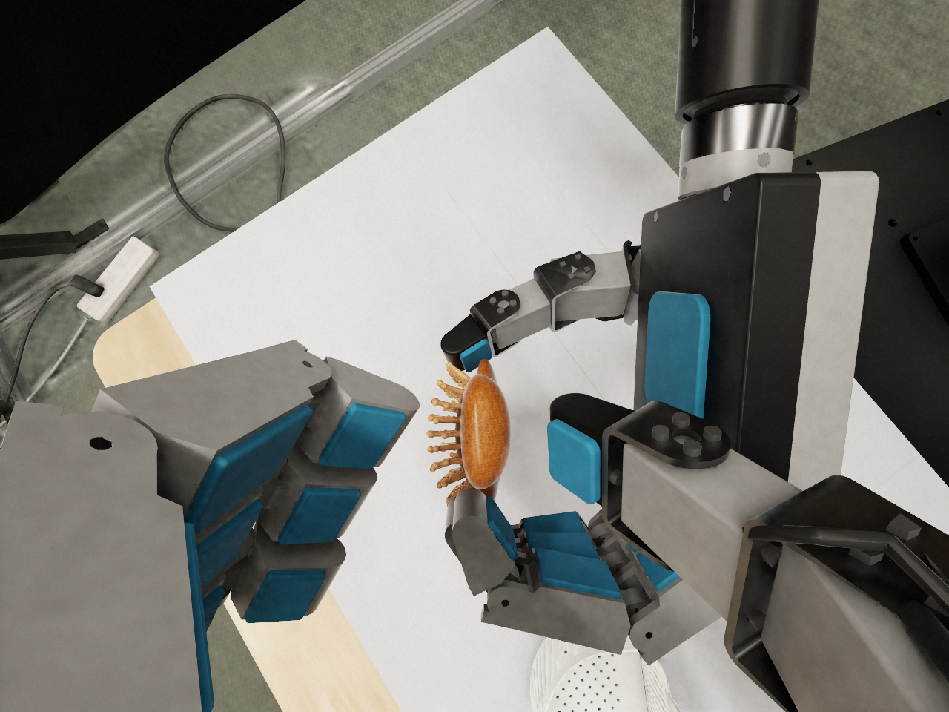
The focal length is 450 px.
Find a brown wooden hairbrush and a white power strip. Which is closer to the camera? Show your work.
Brown wooden hairbrush: pixel (479, 463), depth ≈ 11.0 cm
White power strip: pixel (119, 288), depth ≈ 107.2 cm
Depths: 11.0 < 107.2
Closer to the camera: brown wooden hairbrush
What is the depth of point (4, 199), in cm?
110.4
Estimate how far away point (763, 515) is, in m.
0.082
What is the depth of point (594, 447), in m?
0.121
